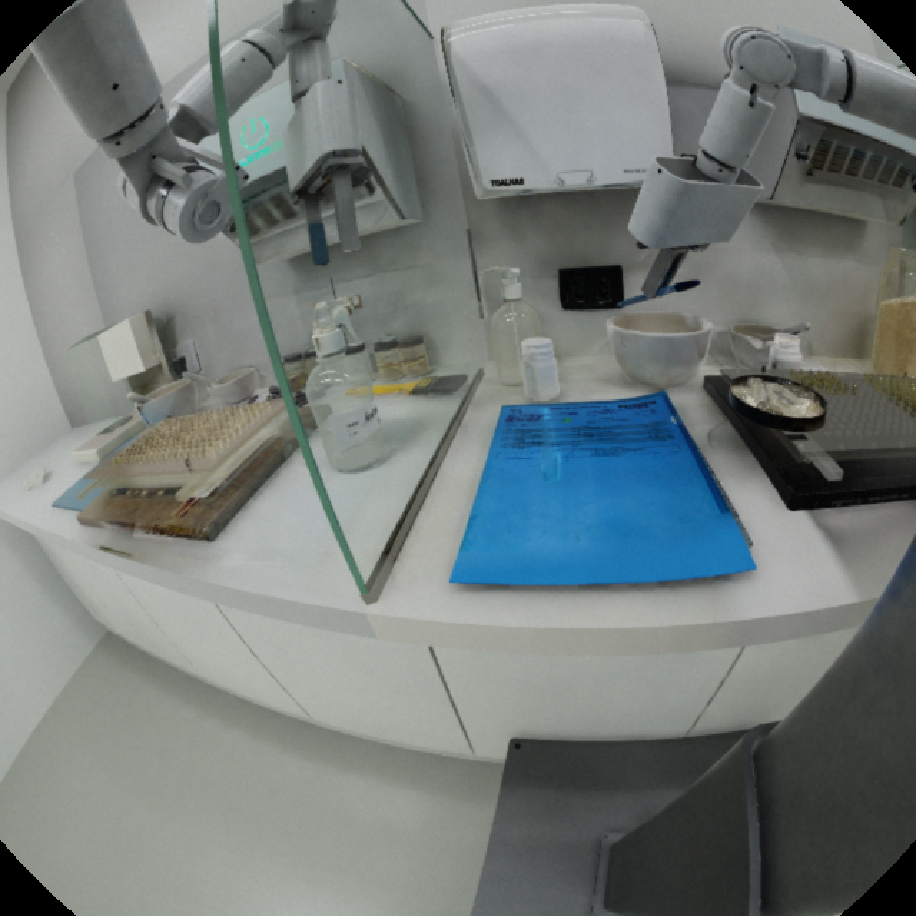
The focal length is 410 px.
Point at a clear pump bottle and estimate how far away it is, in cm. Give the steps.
Position in the image: (508, 335)
Edge pixels: (490, 329), (539, 319)
Span in the image = √((539 - 490)² + (329 - 319)²) = 50 px
True span ≈ 7.7 cm
Depth = focal length · true span / span in the image = 410 · 7.7 / 50 = 63.1 cm
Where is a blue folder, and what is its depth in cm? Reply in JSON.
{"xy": [534, 517], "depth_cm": 33.7}
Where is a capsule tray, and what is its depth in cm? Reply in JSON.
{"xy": [209, 460], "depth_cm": 43.8}
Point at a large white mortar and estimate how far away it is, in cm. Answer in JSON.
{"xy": [681, 357], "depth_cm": 49.9}
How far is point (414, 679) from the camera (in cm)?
64.0
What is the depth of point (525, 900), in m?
0.387
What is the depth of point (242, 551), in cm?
37.4
